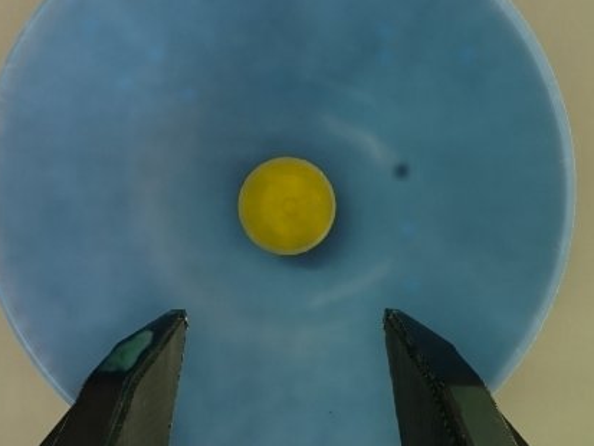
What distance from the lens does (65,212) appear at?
3.74 inches

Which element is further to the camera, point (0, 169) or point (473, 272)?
point (473, 272)

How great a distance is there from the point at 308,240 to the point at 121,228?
5.9 centimetres

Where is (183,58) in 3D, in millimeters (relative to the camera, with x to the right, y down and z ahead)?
(-34, -48, 106)

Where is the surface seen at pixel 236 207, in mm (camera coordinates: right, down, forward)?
(-22, -5, 130)

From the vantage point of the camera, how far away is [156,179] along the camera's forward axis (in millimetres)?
119

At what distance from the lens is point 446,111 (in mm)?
109

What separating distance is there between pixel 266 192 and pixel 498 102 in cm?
6.5

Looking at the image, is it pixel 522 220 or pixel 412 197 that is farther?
pixel 412 197

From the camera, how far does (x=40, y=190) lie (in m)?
0.087

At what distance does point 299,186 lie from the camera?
107 millimetres

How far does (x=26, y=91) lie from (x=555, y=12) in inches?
6.79

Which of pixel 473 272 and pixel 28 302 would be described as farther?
pixel 473 272

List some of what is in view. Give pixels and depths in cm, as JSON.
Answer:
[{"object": "lemon", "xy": [278, 189], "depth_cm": 10.6}]

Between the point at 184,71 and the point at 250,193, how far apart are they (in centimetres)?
4.2

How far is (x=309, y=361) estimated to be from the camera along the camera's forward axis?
119mm

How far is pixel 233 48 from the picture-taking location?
0.363 ft

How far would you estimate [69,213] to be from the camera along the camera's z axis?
0.316 ft
